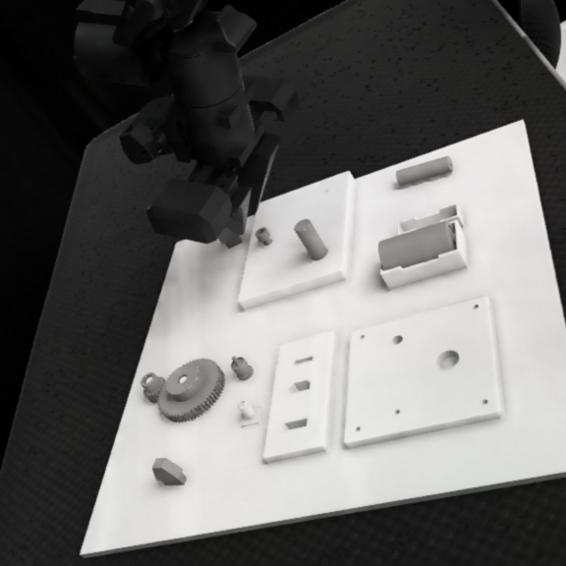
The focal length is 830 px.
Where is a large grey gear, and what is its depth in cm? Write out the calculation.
Location: (180, 405)
Endpoints: (165, 416), (217, 364)
Span in the image = √((217 − 165)² + (416 − 364)²) = 74 px
True span ≈ 6.2 cm
Distance = focal length × true span ÷ span in the image = 830 × 6.2 ÷ 74 = 69.5 cm
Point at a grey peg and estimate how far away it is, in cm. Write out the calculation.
Location: (306, 236)
Endpoints: (299, 221), (322, 258)
Span in the image = √((322 − 299)² + (258 − 221)²) = 44 px
True span ≈ 4.0 cm
Distance = focal length × true span ÷ span in the image = 830 × 4.0 ÷ 44 = 75.5 cm
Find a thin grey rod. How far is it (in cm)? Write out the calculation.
Location: (433, 169)
Endpoints: (397, 178), (452, 163)
Span in the image = √((452 − 397)² + (178 − 163)²) = 57 px
True span ≈ 5.2 cm
Distance = focal length × true span ÷ span in the image = 830 × 5.2 ÷ 57 = 75.7 cm
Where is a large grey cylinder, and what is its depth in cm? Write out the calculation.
Location: (404, 244)
Endpoints: (380, 258), (455, 234)
Span in the image = √((455 − 380)² + (258 − 234)²) = 79 px
True span ≈ 6.2 cm
Distance = focal length × true span ÷ span in the image = 830 × 6.2 ÷ 79 = 65.1 cm
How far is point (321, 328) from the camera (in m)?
0.694
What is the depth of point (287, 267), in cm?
75.7
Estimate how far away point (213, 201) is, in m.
0.662
